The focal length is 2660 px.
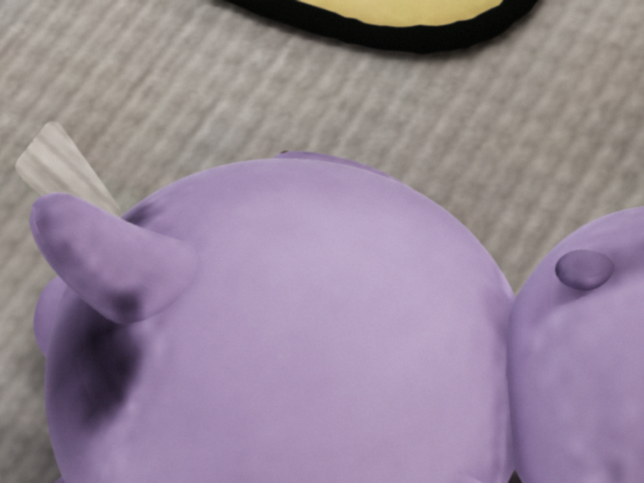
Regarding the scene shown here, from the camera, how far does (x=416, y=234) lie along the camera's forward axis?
0.651 meters

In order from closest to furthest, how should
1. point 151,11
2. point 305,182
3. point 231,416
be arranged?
1. point 231,416
2. point 305,182
3. point 151,11

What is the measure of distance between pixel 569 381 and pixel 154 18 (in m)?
0.246

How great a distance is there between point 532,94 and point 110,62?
129 millimetres

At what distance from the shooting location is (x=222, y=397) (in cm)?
61.9

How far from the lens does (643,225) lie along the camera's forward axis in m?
0.637

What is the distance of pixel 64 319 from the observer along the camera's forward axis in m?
0.657

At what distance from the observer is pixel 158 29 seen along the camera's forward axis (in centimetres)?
81.6

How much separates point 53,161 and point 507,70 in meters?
0.194

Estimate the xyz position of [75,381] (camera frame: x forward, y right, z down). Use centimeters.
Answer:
(64.2, -6.0, 3.4)

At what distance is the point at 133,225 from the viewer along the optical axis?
0.637 meters

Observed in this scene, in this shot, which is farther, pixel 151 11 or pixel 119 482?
pixel 151 11

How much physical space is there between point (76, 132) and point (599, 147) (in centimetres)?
15.4

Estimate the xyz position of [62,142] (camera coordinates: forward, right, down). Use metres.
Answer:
(0.652, -0.064, -0.024)

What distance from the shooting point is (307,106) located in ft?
2.595

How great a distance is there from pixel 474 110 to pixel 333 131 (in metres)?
0.042

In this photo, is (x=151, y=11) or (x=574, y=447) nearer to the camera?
(x=574, y=447)

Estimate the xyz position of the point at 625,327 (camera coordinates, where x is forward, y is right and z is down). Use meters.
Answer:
(0.618, 0.071, 0.020)

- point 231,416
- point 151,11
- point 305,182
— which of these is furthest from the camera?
point 151,11

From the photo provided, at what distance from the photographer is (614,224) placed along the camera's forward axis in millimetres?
642

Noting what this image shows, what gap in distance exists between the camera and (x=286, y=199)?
2.139 feet

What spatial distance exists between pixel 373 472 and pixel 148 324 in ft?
0.212

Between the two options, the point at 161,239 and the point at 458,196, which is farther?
the point at 458,196
